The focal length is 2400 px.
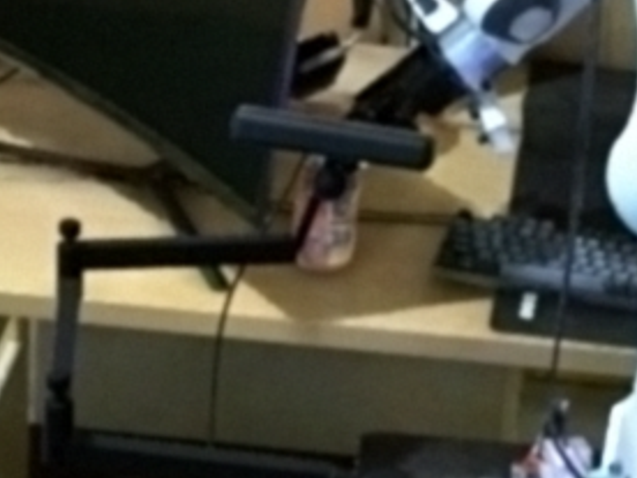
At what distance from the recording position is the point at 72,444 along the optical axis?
1.877m

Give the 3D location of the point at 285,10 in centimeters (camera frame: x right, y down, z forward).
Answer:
(-3.3, -22.5, 238.8)

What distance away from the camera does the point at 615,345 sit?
8.316 ft

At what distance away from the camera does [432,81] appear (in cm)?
256.0

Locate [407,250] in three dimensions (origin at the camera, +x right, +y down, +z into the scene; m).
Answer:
(0.101, 0.013, 2.721)

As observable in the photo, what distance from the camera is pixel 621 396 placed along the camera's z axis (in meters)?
2.758

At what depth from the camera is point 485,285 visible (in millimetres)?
2633

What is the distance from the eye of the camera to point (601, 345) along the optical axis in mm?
2537

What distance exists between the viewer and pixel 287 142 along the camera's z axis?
6.685 feet

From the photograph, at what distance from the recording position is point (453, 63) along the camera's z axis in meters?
2.544
